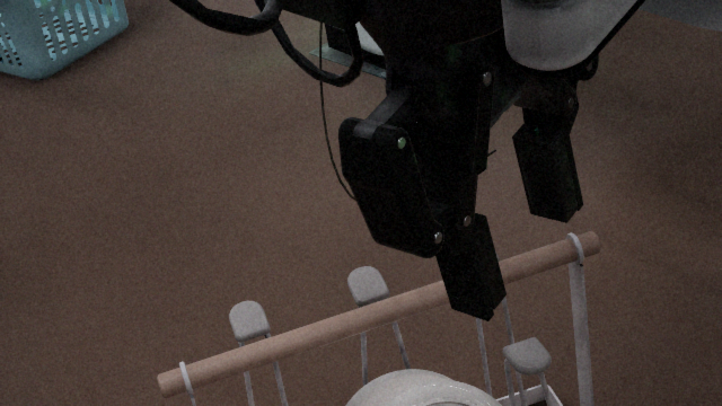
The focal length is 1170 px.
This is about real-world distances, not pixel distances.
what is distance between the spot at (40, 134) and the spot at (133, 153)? Estimated: 126 mm.
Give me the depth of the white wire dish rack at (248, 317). Maybe 648 mm.
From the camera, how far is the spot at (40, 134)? I'd say 1191 mm.
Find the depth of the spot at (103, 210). It's 1055 mm away.
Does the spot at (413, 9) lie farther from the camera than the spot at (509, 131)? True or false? false
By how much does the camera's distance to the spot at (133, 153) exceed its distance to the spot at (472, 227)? 668 mm.
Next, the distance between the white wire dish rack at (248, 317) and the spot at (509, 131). That's roughly 476 mm.
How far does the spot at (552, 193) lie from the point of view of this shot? Approximately 520 mm.
